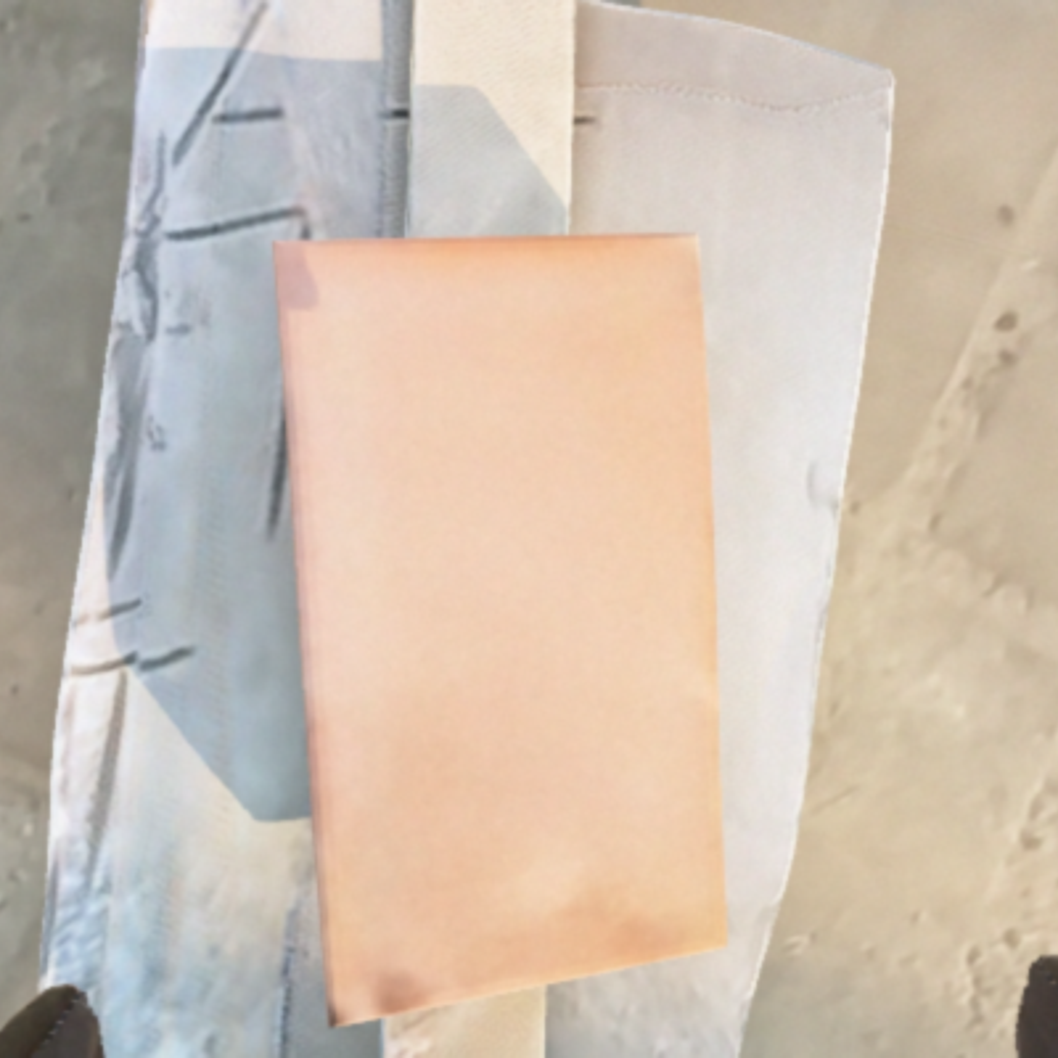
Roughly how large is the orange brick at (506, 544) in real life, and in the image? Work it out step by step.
True size ≈ 14.5 cm
Edges: (485, 235), (536, 986)
Apparent size = √((536 - 485)² + (986 - 235)²) = 753 px
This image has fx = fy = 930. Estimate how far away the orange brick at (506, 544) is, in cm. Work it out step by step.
Depth = focal length · true size / apparent size = 930 · 14.5 / 753 = 17.9 cm
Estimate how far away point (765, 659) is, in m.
0.25
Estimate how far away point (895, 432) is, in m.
0.35
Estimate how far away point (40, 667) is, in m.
0.29
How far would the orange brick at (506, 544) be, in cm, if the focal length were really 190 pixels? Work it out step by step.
Depth = focal length · true size / apparent size = 190 · 14.5 / 753 = 3.7 cm
